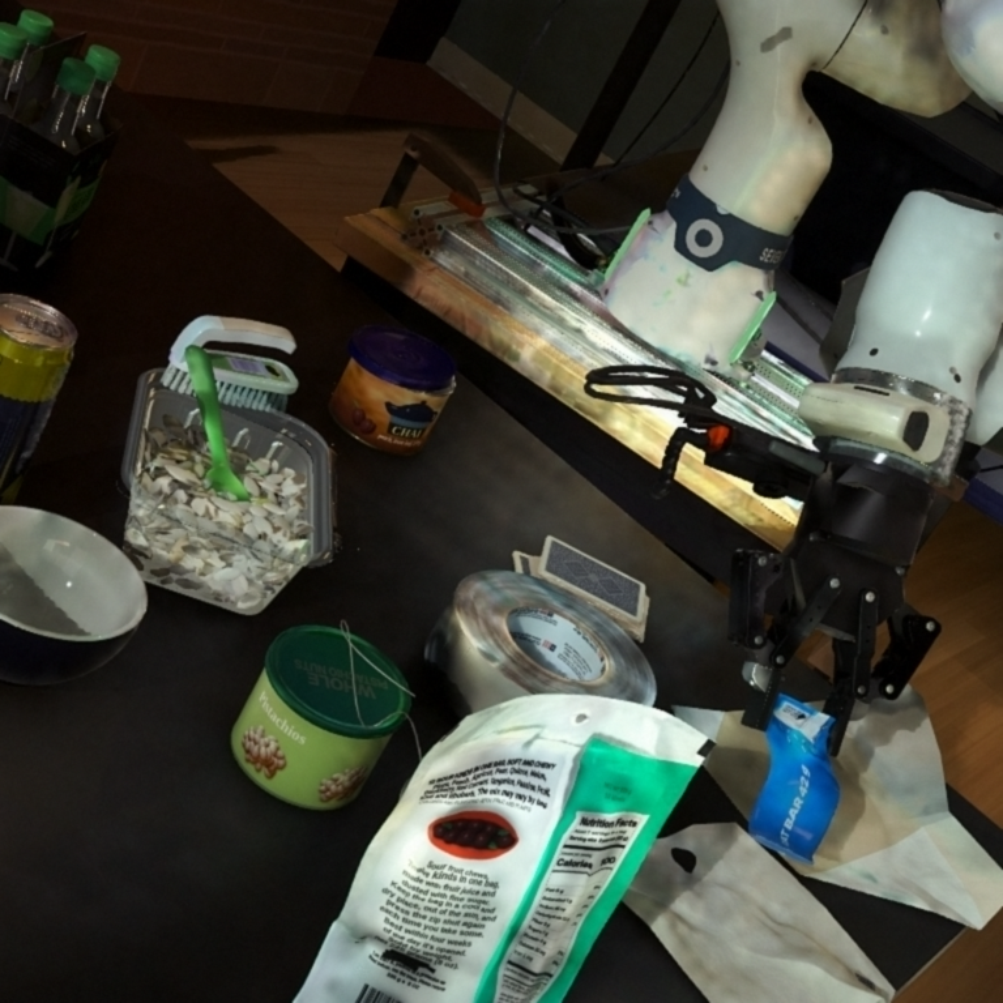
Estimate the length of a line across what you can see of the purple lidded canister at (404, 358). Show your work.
Real size ≈ 8.8 cm
Edge pixels: (351, 337), (454, 379)
Apparent size = √((454 − 351)² + (379 − 337)²) = 111 px
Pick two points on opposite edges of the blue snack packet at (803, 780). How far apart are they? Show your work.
Real size ≈ 4.3 cm
Edge pixels: (769, 774), (839, 787)
Apparent size = √((839 − 769)² + (787 − 774)²) = 71 px
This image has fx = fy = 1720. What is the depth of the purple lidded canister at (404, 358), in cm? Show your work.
Distance from the camera = focal length × real size / apparent size = 1720 × 8.8 / 111 = 136.4 cm
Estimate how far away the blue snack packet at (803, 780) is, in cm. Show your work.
Distance from the camera = focal length × real size / apparent size = 1720 × 4.3 / 71 = 104.2 cm
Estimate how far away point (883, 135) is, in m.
2.001
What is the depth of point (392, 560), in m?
1.249
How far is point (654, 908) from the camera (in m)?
1.032
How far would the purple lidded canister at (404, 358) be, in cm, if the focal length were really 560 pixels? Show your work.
Distance from the camera = focal length × real size / apparent size = 560 × 8.8 / 111 = 44.4 cm
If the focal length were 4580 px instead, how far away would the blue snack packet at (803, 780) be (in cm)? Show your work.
Distance from the camera = focal length × real size / apparent size = 4580 × 4.3 / 71 = 277.4 cm
